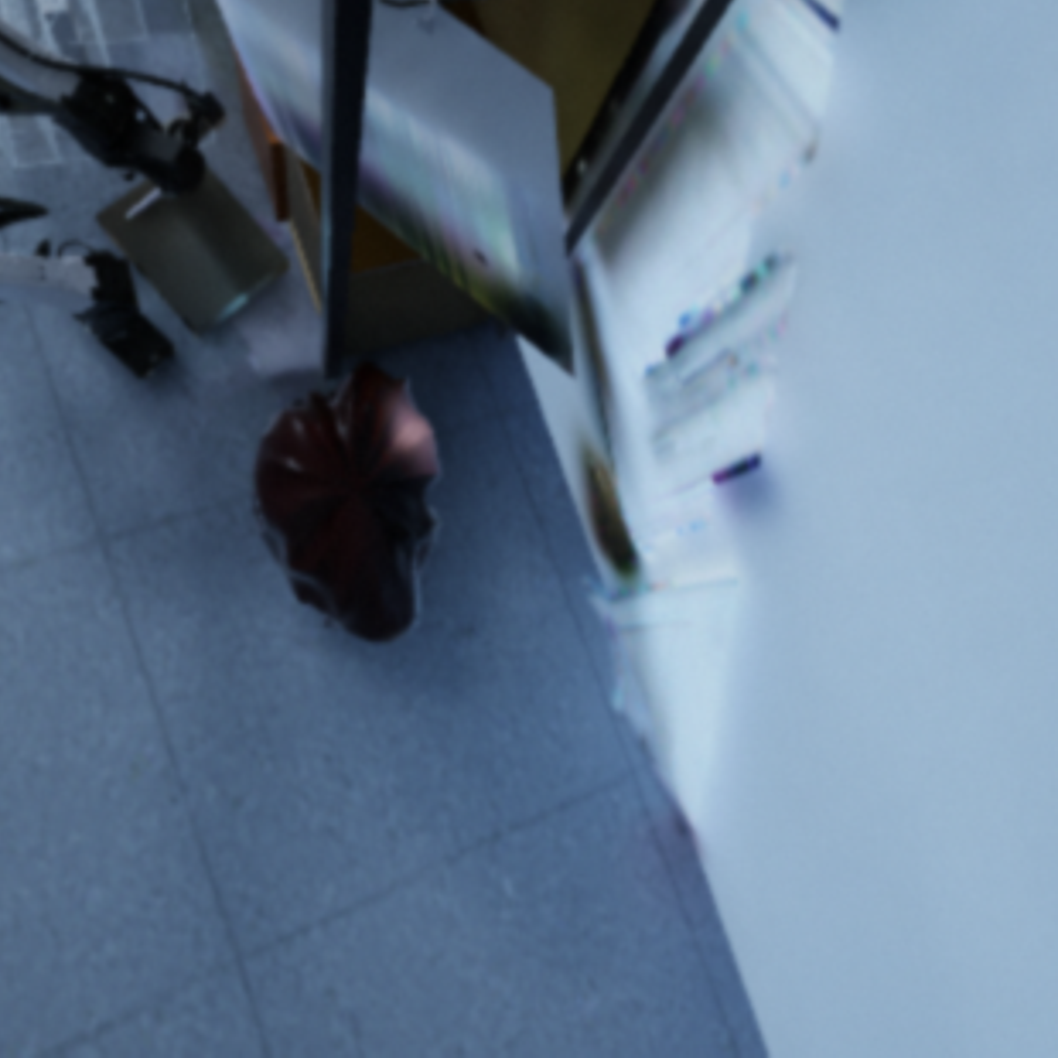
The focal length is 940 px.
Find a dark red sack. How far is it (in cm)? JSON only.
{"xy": [353, 561], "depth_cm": 118.3}
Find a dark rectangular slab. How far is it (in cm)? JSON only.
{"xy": [209, 257], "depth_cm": 141.2}
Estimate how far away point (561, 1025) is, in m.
1.370
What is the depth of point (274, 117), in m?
0.949
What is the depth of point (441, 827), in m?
1.379
